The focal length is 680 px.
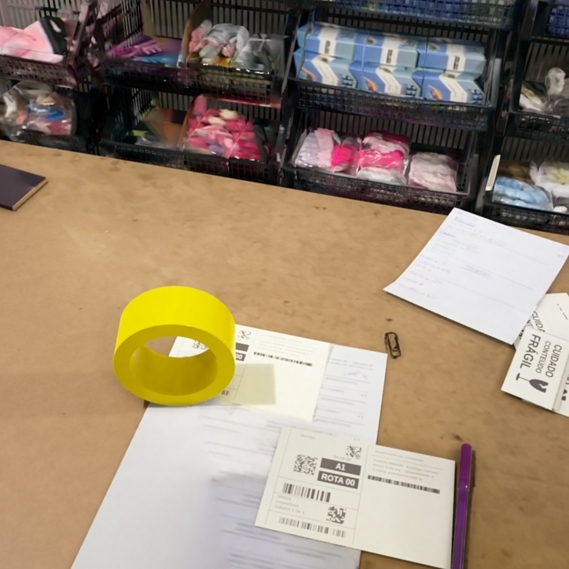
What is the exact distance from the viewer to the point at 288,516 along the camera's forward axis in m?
0.544

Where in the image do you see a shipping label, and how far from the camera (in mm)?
(337, 479), 571 mm

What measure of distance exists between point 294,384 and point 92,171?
0.466 metres

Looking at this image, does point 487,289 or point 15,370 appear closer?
point 15,370

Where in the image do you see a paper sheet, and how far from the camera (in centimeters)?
(468, 272), 79.1 centimeters

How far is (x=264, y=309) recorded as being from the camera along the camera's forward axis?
2.410 feet

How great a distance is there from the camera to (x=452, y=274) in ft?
2.583

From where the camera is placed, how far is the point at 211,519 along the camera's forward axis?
0.541 m

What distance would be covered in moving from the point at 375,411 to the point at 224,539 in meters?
0.185

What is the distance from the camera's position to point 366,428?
2.019 feet

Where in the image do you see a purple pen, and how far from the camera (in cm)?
(466, 472), 57.4 cm

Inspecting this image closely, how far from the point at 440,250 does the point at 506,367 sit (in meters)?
0.193

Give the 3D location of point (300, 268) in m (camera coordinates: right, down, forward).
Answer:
(0.019, -0.018, 0.790)

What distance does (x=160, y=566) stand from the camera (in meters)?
0.510

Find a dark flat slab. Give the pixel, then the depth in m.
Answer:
(4,188), 0.880 m

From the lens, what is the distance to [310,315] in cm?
73.0

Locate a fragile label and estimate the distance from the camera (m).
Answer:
(534, 380), 0.663 m

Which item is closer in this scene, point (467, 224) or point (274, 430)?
point (274, 430)

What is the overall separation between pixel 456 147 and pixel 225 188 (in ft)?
5.053

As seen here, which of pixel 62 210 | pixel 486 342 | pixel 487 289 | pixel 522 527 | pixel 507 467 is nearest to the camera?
pixel 522 527

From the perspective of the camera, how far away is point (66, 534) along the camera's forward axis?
530mm

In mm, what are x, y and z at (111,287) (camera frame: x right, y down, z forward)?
(-191, 3, 753)
